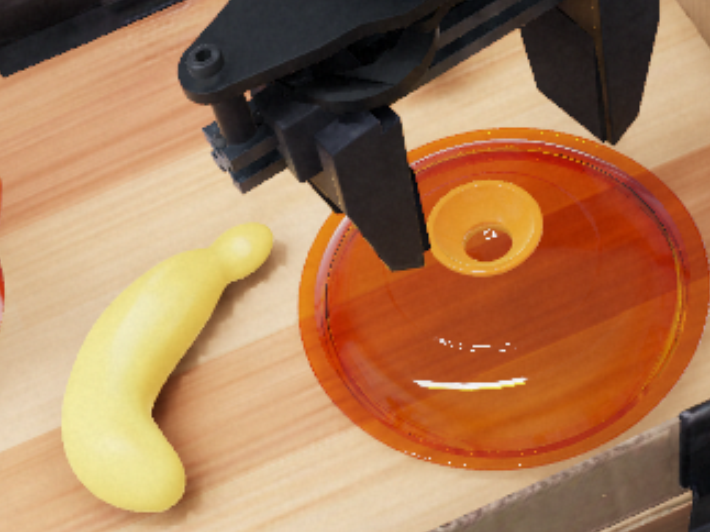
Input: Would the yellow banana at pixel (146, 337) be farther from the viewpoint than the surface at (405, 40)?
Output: Yes.
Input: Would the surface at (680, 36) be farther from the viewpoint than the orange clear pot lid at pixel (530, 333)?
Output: Yes.
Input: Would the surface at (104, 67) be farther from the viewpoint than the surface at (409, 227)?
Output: Yes.
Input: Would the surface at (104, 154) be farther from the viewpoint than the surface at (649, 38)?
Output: Yes.
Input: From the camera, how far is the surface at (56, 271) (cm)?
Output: 40.7 cm.
